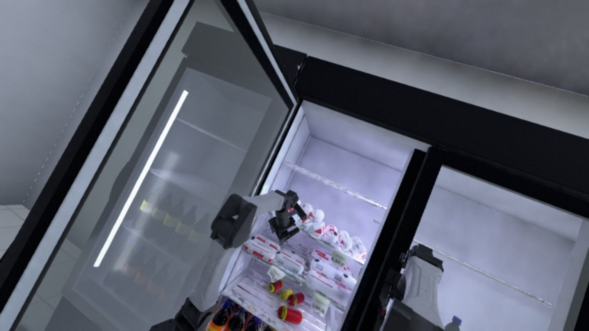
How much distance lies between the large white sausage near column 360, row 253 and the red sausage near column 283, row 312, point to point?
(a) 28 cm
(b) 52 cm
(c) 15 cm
(b)
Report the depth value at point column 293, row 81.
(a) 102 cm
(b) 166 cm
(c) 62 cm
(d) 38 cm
(a)
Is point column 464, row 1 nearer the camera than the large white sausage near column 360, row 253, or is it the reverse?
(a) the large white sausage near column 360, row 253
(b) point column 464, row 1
(a)
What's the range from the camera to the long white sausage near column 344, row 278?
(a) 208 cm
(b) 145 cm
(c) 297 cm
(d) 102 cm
(d)
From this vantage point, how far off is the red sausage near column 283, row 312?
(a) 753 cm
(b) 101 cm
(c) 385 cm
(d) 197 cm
(b)
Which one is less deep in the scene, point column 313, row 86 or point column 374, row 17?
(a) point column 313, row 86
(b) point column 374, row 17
(a)
